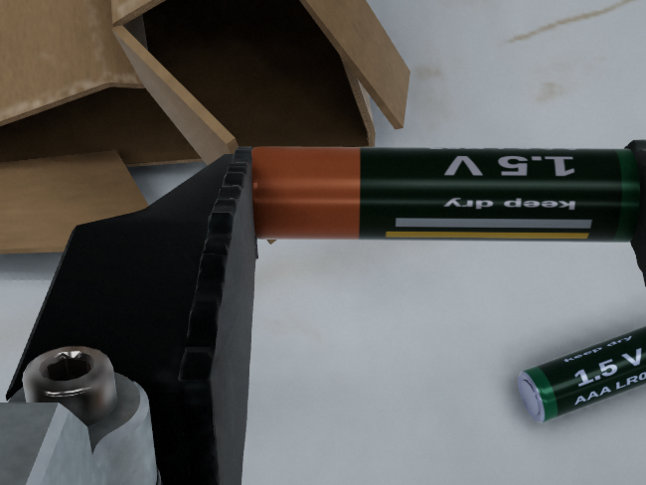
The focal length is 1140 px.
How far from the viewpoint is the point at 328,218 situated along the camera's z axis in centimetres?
12.4

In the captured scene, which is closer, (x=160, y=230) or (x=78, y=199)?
(x=160, y=230)

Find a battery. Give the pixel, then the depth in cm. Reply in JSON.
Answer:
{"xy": [443, 184], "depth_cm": 12.3}

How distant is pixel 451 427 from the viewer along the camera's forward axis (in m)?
0.214

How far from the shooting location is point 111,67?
0.194 metres

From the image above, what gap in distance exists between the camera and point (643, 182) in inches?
4.76

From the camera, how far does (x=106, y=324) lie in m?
0.083

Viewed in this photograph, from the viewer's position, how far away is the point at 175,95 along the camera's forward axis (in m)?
0.165

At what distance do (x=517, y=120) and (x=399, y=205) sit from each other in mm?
122

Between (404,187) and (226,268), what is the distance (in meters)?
0.038

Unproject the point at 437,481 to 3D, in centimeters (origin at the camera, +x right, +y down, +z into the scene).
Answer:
(2.1, 4.4, 21.0)

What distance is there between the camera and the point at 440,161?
0.124m

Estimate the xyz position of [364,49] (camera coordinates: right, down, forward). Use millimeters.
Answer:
(6, -30, 179)

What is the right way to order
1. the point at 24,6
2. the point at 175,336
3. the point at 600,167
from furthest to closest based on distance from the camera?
the point at 24,6, the point at 600,167, the point at 175,336

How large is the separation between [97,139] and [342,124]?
0.159ft

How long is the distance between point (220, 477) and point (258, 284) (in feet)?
0.464

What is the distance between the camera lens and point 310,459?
0.210m

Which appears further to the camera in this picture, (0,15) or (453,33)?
(453,33)
